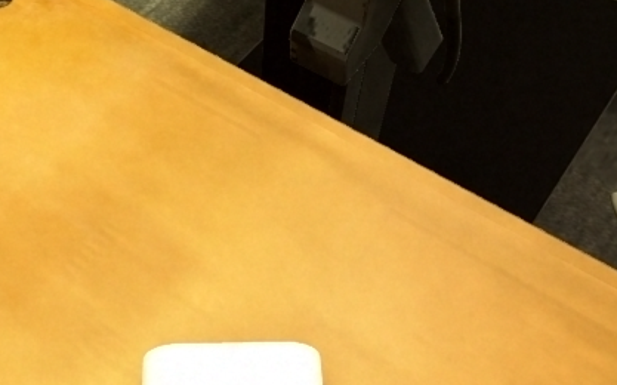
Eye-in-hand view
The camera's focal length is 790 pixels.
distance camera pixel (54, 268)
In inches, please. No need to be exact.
9 inches
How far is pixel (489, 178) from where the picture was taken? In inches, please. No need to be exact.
38 inches
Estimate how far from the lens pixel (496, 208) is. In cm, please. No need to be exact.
24 centimetres
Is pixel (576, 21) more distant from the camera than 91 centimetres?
yes
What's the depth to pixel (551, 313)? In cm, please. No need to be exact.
22 centimetres
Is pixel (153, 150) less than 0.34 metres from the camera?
yes
